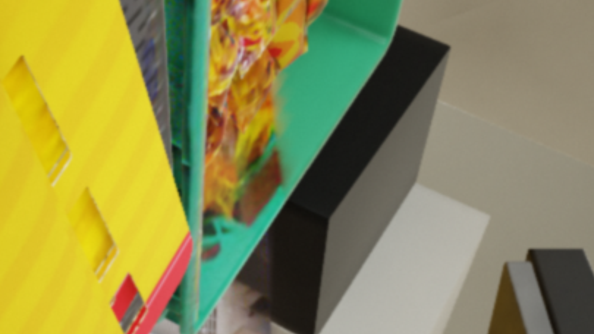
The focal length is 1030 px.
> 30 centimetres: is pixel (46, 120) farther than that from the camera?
no
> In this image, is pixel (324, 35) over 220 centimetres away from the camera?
no
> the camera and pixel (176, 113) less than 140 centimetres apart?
yes
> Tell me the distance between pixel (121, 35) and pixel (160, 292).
11.9 centimetres
